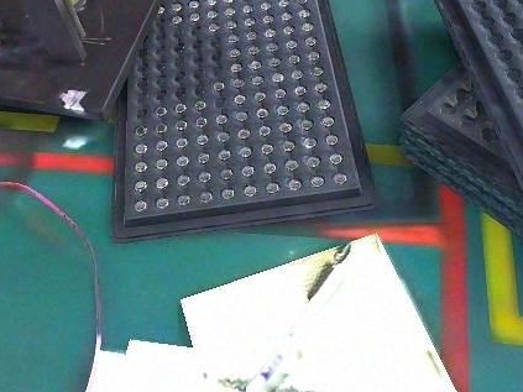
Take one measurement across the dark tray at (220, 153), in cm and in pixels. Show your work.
Real size ≈ 21.9 cm
Edge pixels: (115, 123), (351, 91)
Apparent size = √((351 - 115)² + (123 - 91)²) = 238 px
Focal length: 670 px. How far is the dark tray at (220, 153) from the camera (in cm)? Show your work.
Distance = focal length × real size / apparent size = 670 × 21.9 / 238 = 61.7 cm
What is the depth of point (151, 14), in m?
0.681
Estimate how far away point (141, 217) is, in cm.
54.8
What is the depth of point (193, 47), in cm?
66.6
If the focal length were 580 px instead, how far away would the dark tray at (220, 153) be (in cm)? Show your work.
Distance = focal length × real size / apparent size = 580 × 21.9 / 238 = 53.4 cm
